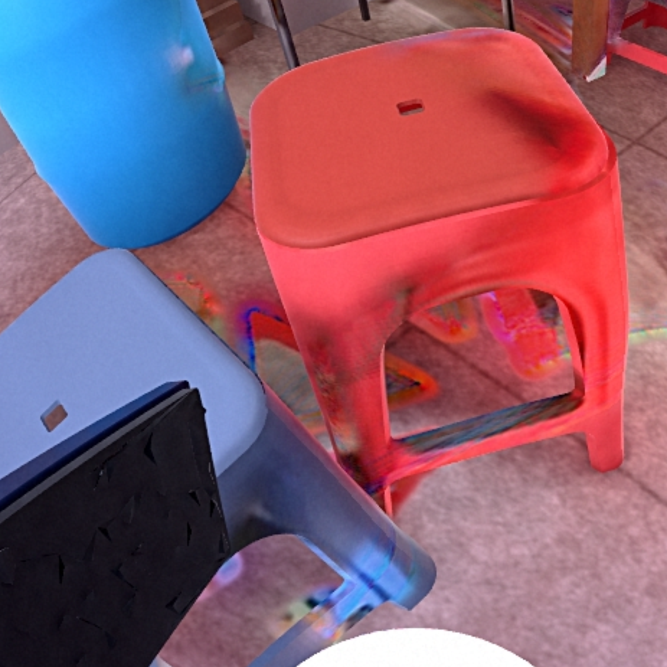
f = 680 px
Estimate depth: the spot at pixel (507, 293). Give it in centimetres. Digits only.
103.0

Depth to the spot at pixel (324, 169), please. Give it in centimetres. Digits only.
57.1

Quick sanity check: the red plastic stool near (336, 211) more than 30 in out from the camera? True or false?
False.

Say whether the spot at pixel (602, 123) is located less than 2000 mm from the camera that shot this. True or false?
True.

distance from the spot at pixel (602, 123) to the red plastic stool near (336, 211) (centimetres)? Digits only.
94.1

